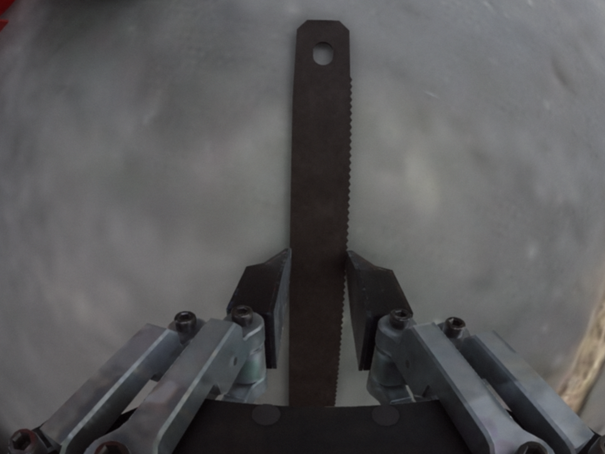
quick q: the surface at <314, 390> farther from cam than the surface at <262, 309>? Answer: yes
Length of the straight line joining the surface at <340, 192> and the surface at <312, 312>? A rough figure will do. Use a full sentence. Answer: distance from the surface at <340, 192> to the surface at <312, 312> is roughly 2 inches
Could you check if the surface at <317, 153> is closer to the camera than 8 inches? Answer: yes
